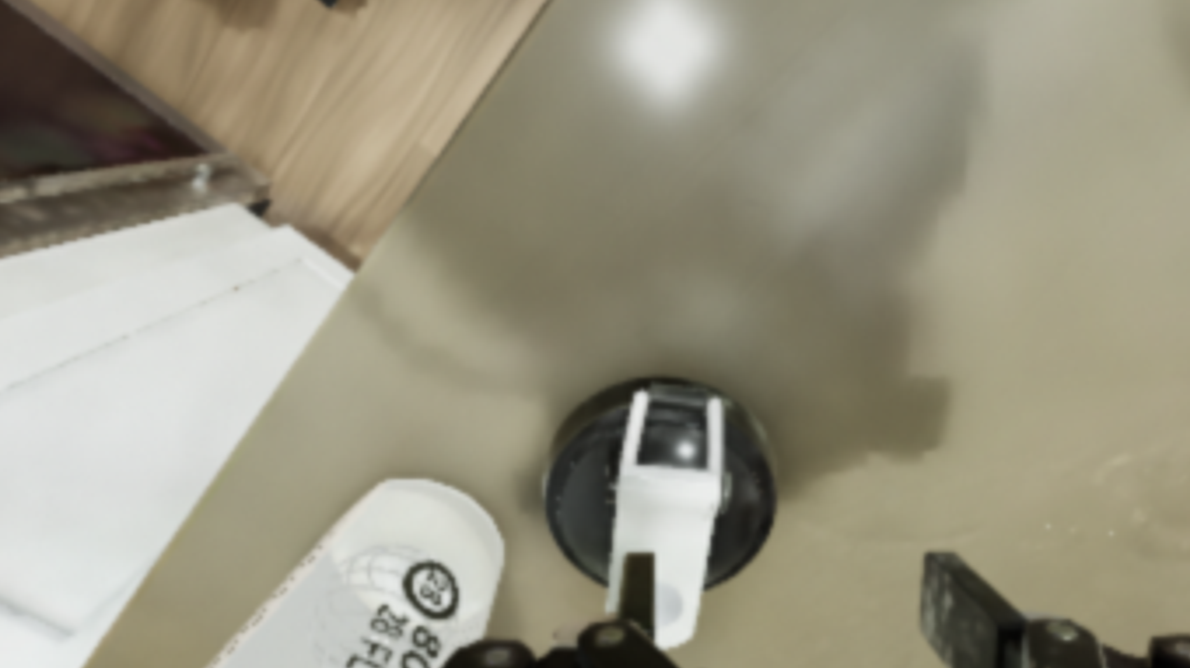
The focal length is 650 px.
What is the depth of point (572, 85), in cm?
21.0
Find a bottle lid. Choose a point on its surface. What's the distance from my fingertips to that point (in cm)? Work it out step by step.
Where the fingertips would meet: pixel (785, 583), depth ≈ 16.6 cm
Bottle lid: pixel (694, 501), depth ≈ 22.2 cm
Ahead = object depth - fingertip depth = 22.2 - 16.6 = 5.6 cm
Right of the fingertips ≈ -2.2 cm
Down from the fingertips ≈ -1.2 cm
Straight-line distance = √(ahead² + right² + down²) = √(5.6² + (-2.2)² + (-1.2)²) = 6.1 cm
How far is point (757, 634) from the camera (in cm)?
31.4
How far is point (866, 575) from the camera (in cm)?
30.0
